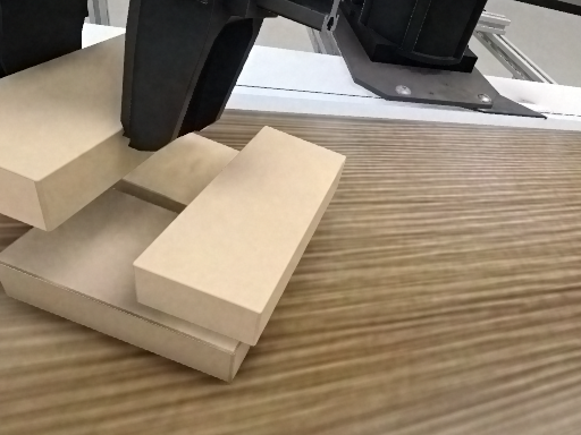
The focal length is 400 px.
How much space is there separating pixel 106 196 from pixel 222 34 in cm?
5.8

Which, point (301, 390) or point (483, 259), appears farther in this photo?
point (483, 259)

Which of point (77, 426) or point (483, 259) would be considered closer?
point (77, 426)

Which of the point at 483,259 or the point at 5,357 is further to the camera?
the point at 483,259

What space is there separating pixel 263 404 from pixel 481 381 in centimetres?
6.1

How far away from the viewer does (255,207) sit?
112mm

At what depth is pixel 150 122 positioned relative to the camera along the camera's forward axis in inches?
3.70

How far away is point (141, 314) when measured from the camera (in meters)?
0.107

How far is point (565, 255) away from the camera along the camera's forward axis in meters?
0.151

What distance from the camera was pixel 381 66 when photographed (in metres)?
0.258

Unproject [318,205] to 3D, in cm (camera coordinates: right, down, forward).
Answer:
(1.0, -0.4, 11.5)

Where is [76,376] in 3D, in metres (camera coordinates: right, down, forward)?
(-0.044, 0.033, 0.114)

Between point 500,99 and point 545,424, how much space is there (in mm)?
228

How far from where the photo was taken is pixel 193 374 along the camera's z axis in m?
0.115

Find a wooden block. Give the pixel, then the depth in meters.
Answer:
[22, 138], 0.092 meters

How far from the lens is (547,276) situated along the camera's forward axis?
5.63 inches

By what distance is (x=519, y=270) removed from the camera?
14.4 centimetres

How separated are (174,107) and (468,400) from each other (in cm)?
10.7
